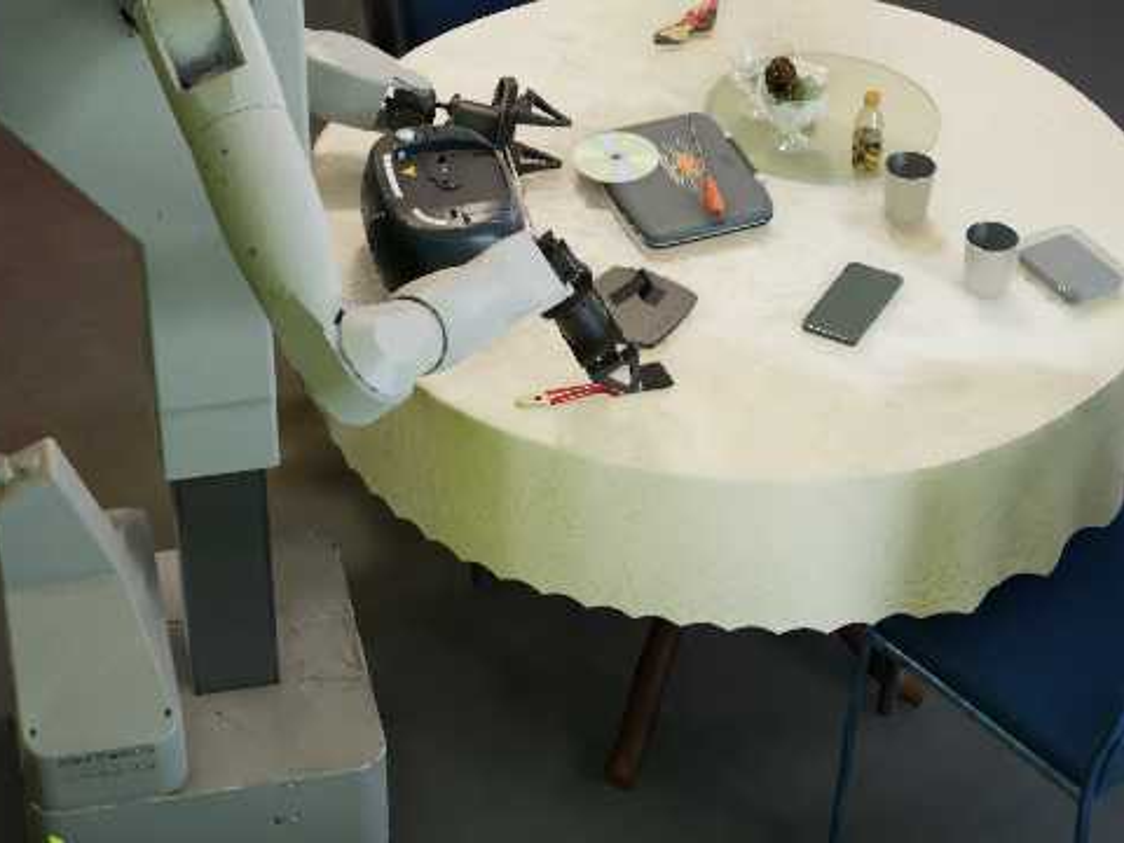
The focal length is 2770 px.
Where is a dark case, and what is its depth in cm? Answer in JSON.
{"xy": [666, 211], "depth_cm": 373.2}
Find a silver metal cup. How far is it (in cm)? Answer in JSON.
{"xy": [900, 179], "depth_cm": 370.3}
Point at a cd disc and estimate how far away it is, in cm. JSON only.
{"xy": [633, 148], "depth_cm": 384.6}
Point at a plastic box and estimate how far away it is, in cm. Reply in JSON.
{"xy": [1054, 256], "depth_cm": 365.9}
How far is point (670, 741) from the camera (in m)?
4.162
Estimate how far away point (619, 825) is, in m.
4.032
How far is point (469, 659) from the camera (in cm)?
430.1
